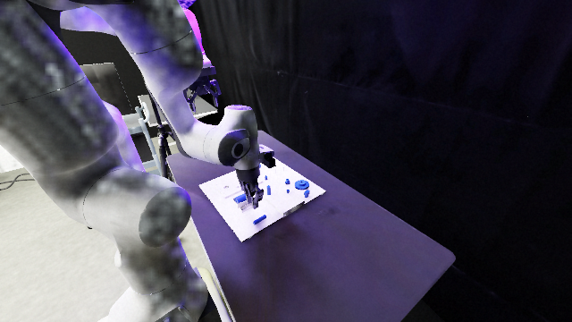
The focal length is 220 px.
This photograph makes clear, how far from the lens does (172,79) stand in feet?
1.22

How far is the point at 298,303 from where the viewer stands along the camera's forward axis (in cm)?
53.6

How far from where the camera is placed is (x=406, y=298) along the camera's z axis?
0.54m

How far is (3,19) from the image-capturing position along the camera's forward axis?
0.20m

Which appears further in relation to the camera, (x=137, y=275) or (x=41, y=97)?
(x=137, y=275)

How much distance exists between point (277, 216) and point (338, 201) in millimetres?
243

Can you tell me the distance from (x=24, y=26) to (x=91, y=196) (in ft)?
0.70

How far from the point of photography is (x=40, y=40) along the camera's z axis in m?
0.22

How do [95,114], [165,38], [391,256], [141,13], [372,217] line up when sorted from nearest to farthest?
[95,114] → [141,13] → [165,38] → [391,256] → [372,217]

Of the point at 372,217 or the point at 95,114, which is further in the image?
the point at 372,217

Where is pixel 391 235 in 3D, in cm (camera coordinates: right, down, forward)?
(33.4, 23.7, 70.0)

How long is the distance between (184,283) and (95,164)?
30.2cm

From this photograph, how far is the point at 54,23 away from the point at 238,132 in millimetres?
338

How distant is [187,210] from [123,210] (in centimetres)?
8.1

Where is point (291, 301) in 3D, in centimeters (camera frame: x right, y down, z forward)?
(1.4, 34.6, 54.0)

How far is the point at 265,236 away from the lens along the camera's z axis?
71.3cm

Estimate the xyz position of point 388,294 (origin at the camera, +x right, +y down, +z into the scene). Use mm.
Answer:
(254, 332, 547)

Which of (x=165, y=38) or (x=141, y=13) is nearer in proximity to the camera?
(x=141, y=13)

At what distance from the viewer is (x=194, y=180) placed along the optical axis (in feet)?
3.28

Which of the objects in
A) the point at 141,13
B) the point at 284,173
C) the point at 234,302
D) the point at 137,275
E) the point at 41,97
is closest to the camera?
the point at 41,97

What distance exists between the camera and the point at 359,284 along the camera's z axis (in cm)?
57.0

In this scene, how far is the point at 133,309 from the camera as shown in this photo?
17.38 inches

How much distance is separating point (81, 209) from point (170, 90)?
0.23 metres
